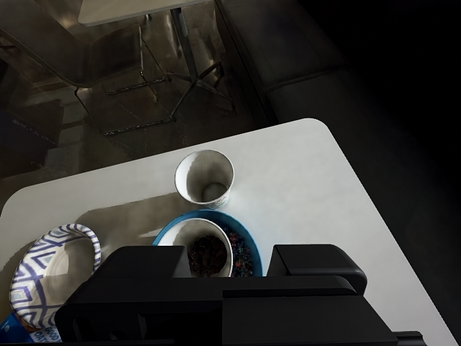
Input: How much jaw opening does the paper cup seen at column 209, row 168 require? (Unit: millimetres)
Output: 89 millimetres
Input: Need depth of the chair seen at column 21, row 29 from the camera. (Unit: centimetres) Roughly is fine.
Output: 87 centimetres
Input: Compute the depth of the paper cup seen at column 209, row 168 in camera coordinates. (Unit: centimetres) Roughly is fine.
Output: 31 centimetres
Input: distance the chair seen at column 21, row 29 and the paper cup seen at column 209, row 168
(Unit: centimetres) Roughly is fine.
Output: 138 centimetres
